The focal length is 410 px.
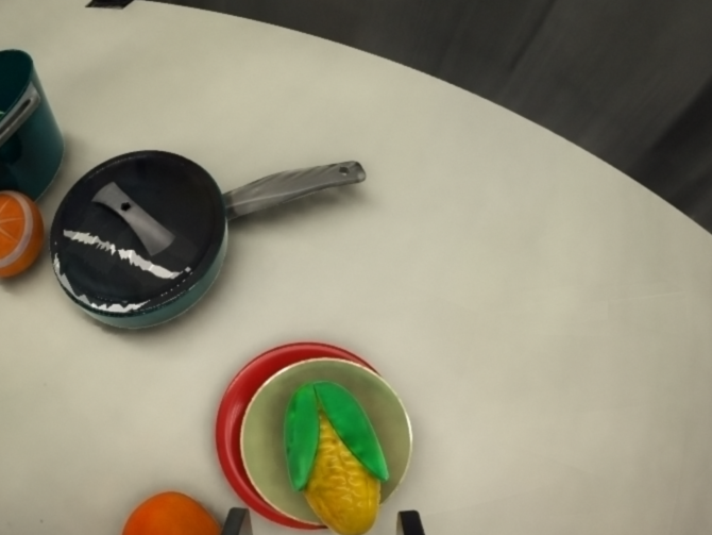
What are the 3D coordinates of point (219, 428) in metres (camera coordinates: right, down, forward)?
(-0.072, 0.085, 0.198)

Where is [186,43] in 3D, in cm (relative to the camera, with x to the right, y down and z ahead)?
(-16.5, -22.2, 34.1)

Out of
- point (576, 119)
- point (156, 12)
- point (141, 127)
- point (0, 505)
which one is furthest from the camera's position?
point (576, 119)

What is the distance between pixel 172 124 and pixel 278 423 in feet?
0.78

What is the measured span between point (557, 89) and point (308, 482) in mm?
489

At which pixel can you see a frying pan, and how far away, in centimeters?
(334,177), 26.2 centimeters

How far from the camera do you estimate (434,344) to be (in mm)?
252

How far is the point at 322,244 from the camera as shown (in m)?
0.27

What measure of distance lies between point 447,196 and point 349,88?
0.438 feet

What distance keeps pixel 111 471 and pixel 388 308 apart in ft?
0.64

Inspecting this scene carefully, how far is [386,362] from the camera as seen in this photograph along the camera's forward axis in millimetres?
242

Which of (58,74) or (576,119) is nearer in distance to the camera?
(58,74)

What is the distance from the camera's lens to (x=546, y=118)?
1.542 ft

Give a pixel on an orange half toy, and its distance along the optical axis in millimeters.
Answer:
[0, 250], 186 millimeters

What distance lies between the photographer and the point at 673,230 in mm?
360

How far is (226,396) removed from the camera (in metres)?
0.21

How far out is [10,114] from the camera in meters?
0.17

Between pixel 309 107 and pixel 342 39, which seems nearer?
pixel 309 107

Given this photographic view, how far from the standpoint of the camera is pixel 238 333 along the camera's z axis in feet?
0.76
